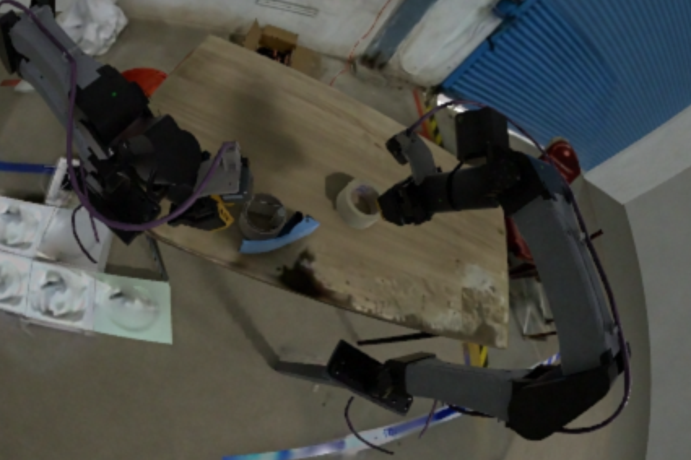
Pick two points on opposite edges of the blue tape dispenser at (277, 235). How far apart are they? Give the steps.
True size ≈ 13.9 cm
Edge pixels: (246, 253), (312, 217)
Size in pixels = √((312 − 246)² + (253 − 217)²) = 75 px
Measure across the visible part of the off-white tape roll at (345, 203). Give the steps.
True size ≈ 9.7 cm
Edge pixels: (344, 187), (376, 220)
Size in pixels = √((376 − 344)² + (220 − 187)²) = 46 px
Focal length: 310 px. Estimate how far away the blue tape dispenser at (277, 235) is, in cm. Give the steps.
Distance = focal length × true size / size in pixels = 310 × 13.9 / 75 = 57.5 cm
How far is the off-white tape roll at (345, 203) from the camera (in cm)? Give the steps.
Distance = focal length × true size / size in pixels = 310 × 9.7 / 46 = 65.4 cm
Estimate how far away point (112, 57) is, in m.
1.33
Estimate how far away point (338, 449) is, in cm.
110.2
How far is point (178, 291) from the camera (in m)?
1.11
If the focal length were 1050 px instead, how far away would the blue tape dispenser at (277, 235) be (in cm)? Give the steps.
Distance = focal length × true size / size in pixels = 1050 × 13.9 / 75 = 194.6 cm
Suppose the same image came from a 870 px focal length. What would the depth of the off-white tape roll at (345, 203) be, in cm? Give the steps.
Distance = focal length × true size / size in pixels = 870 × 9.7 / 46 = 183.5 cm
